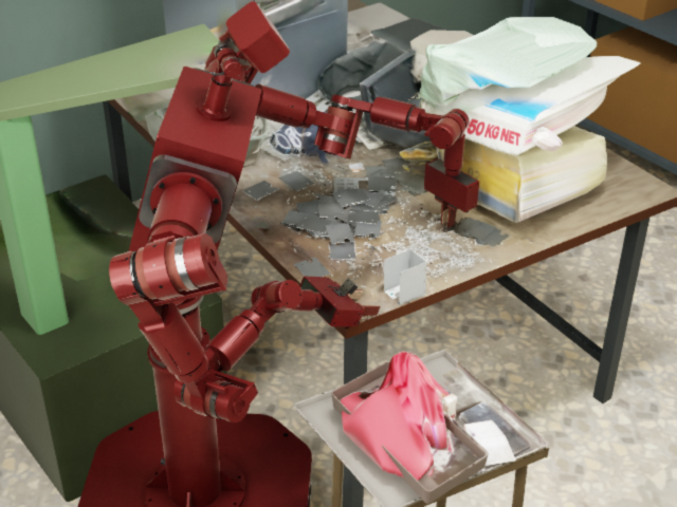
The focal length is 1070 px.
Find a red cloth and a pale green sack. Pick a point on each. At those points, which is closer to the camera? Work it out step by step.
Red cloth: pixel (404, 410), depth ≈ 224.1 cm
Pale green sack: pixel (506, 59), depth ≈ 249.7 cm
Depths: 224.1 < 249.7
Closer: red cloth
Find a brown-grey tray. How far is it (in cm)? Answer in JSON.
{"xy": [469, 448], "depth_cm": 224.6}
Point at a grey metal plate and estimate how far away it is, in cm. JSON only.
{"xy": [311, 222], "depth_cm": 267.4}
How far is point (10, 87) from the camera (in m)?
2.512
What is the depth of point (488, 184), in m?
2.644
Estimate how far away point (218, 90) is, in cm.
197.6
